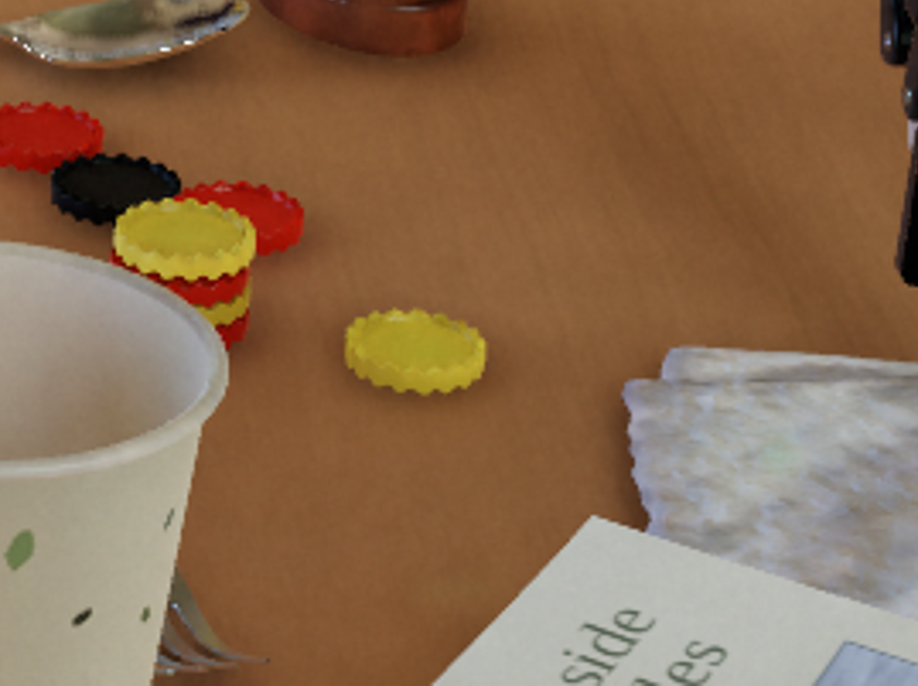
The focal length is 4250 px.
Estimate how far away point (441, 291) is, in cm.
101.4
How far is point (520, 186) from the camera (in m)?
1.075
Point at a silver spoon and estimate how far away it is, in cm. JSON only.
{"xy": [59, 42], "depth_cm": 113.4}
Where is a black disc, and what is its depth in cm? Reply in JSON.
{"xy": [107, 199], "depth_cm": 104.0}
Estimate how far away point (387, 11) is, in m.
1.142
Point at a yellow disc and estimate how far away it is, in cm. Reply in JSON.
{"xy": [373, 343], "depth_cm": 97.7}
